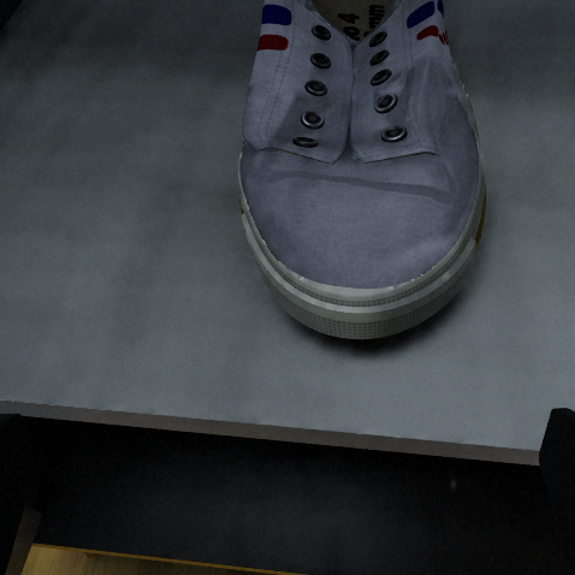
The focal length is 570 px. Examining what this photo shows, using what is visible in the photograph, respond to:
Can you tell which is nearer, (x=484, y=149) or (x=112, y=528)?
(x=484, y=149)

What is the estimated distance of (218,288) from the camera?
0.724 ft

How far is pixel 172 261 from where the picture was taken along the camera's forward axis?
22.9 cm

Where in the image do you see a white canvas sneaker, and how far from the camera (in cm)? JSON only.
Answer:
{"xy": [403, 196], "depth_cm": 18.2}

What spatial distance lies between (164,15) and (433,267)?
0.812 ft

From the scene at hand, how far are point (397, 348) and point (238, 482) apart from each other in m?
0.22

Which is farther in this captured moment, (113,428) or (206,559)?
(113,428)

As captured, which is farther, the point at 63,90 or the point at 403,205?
the point at 63,90

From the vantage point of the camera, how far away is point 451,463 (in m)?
0.38

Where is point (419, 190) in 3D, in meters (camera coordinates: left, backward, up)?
(-0.043, -0.184, 0.032)

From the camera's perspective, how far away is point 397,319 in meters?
0.18

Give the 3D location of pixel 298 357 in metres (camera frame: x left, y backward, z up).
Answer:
(-0.004, -0.203, -0.025)

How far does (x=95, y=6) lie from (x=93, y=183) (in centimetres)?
15.0

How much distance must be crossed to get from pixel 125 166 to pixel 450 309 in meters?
0.16

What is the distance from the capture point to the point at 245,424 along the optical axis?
0.628 ft

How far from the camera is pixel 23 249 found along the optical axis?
237mm

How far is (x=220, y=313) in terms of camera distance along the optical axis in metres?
0.21

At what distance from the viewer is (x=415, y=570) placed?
0.35m
